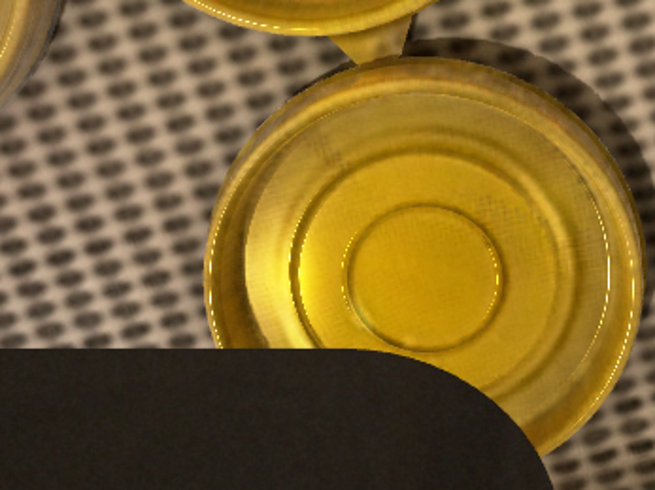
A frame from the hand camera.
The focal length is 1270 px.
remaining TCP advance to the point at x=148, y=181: 84mm.
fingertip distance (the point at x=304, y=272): 85mm.
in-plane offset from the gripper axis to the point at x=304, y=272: Left by 24mm, then down by 22mm.
